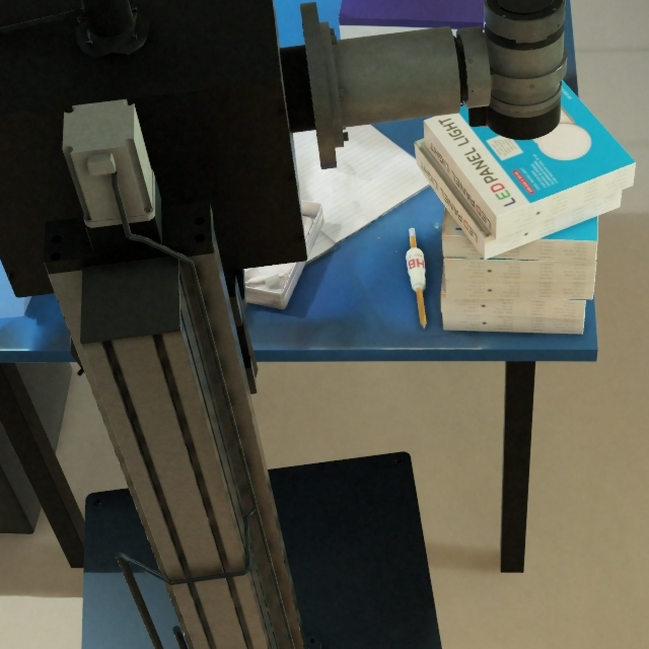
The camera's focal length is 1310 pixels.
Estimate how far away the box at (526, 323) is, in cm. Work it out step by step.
Actual size: about 17.4 cm
Endpoints: (443, 321), (584, 325)
Size in the image = sqrt((584 - 443)^2 + (325 - 321)^2) = 141 px
Distance from the camera = focal length * actual size / size in the image = 1310 * 17.4 / 141 = 161.7 cm
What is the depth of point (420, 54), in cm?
120.4
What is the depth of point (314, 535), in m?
1.94
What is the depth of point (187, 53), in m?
1.14
